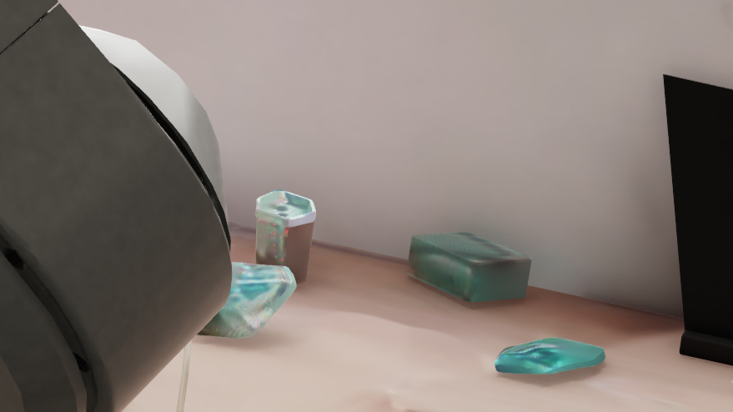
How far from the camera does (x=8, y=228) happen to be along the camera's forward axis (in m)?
0.565

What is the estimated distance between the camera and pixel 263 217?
4.519 ft

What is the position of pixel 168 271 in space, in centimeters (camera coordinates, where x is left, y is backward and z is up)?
(5.5, -59.6, -1.8)

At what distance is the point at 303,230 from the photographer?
1.380 metres

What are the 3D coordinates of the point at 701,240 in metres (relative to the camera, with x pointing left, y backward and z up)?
(-0.209, -1.346, -0.022)

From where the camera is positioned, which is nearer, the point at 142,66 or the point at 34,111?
the point at 34,111

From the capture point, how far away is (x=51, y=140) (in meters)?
0.576

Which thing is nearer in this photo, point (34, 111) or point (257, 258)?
point (34, 111)

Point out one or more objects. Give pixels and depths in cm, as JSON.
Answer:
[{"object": "white cable", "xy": [182, 389], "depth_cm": 118.3}, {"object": "green rectangular block", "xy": [442, 264], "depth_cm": 140.1}, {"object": "black rectangular slab", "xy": [725, 212], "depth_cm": 134.1}]

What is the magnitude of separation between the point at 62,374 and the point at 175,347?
0.044m

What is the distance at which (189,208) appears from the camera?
598 mm

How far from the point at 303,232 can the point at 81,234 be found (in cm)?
80.6

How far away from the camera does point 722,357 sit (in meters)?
1.342

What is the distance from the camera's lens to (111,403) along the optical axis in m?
0.601

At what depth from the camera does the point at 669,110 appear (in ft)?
4.415

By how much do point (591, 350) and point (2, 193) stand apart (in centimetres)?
79.7

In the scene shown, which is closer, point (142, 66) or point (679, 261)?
point (142, 66)

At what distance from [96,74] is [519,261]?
0.830m
